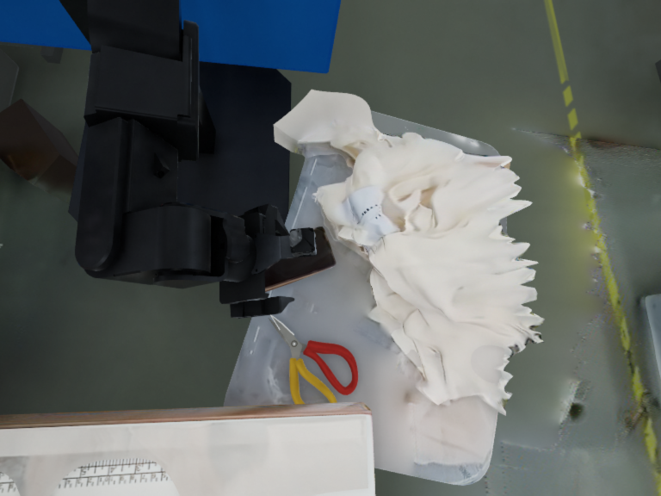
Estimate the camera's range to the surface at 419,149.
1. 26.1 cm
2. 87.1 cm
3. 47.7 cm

3. 47.7 cm

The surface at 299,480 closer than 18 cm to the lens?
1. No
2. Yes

1. No

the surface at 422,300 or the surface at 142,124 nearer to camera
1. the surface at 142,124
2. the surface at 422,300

1. the surface at 142,124

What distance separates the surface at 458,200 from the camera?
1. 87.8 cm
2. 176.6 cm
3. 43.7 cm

3. 43.7 cm

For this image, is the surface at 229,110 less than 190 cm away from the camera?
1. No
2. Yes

2. Yes

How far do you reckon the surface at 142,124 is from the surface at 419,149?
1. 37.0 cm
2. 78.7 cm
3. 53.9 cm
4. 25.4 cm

1. 37.0 cm

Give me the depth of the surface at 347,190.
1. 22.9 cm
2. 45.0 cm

2. 45.0 cm

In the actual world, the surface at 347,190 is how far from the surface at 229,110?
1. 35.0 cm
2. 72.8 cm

2. 72.8 cm

